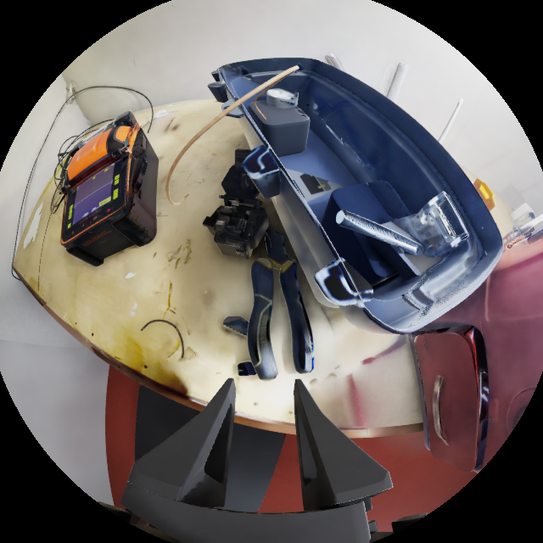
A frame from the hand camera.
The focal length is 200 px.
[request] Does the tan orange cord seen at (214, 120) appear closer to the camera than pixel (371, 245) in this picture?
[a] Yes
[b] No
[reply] [a] Yes
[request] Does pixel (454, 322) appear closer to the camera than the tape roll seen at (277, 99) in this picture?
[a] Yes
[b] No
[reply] [a] Yes
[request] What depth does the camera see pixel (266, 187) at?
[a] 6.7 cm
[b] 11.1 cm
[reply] [b] 11.1 cm
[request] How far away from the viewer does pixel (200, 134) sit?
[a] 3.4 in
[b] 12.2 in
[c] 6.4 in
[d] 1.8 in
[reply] [a] 3.4 in
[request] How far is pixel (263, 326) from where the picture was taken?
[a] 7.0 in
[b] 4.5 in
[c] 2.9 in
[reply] [a] 7.0 in
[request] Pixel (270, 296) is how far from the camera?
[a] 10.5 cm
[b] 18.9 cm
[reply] [b] 18.9 cm
